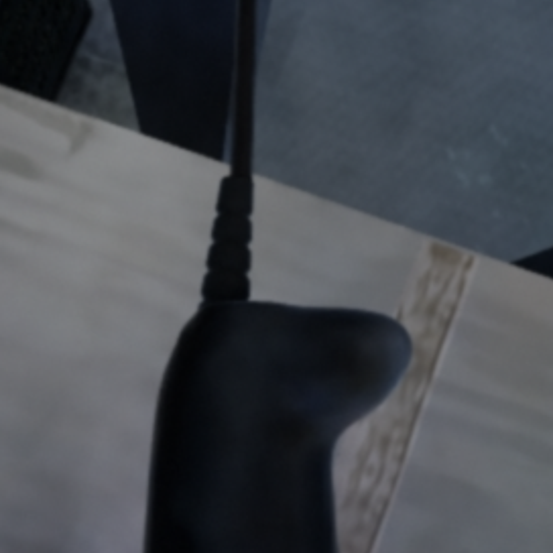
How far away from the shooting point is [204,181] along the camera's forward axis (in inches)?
9.98

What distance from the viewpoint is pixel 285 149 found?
1074mm

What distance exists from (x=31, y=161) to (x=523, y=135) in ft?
3.686

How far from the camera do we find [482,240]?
1100 mm

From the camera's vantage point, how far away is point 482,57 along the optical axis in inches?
46.47

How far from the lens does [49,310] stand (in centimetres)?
22.8

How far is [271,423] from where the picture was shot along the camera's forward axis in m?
0.083

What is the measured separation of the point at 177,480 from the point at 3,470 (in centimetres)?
17.9

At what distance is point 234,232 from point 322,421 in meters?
0.043

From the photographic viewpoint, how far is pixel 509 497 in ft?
0.806

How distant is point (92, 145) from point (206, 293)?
17.9cm

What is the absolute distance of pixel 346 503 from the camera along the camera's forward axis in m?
0.232

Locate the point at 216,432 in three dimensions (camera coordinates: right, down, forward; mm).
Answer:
(-11, 27, 83)

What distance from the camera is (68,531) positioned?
208mm

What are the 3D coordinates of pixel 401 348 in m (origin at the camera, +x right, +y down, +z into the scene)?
(0.021, 0.013, 0.091)

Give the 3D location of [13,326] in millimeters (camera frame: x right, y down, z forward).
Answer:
(-129, 24, 224)
